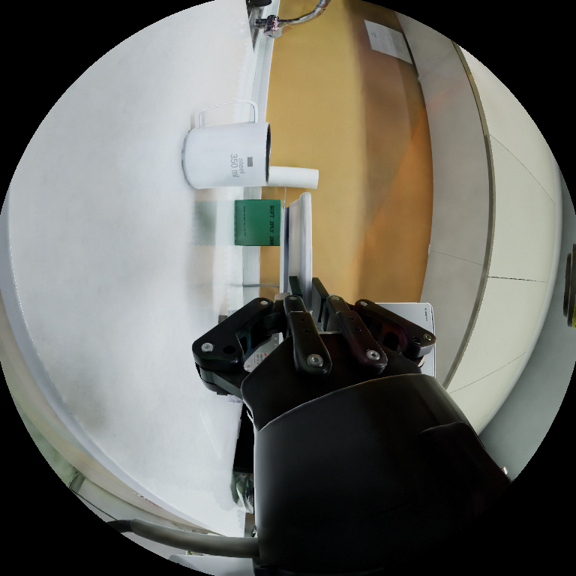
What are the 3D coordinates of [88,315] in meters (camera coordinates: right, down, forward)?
(-0.118, 0.016, 0.079)

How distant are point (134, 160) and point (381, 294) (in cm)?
77.2

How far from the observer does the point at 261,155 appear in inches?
7.04

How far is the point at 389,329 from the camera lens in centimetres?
11.2

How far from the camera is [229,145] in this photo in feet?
0.559

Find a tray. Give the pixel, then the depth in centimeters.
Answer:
(295, 252), 16.8 centimeters

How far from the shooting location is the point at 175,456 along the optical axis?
0.494 feet

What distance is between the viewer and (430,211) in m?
0.616

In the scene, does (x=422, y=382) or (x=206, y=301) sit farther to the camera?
(x=206, y=301)

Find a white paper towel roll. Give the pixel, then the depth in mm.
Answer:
(276, 179), 506 mm

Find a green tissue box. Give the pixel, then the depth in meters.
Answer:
(253, 214), 0.469 meters

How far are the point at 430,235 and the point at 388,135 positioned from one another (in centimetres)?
41.2

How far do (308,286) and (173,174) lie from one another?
17.8cm

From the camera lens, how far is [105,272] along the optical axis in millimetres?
95

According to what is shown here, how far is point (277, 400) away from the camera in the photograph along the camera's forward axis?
0.210 ft

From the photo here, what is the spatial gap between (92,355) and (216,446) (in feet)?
1.105

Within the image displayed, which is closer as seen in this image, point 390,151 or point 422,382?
point 422,382

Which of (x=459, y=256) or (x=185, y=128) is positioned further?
(x=459, y=256)

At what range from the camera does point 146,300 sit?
0.147m

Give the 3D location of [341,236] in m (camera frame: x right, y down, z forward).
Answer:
(0.176, -0.168, 0.641)

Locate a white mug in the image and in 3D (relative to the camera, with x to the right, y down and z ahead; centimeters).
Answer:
(226, 162), at (-6.5, -13.2, 18.1)
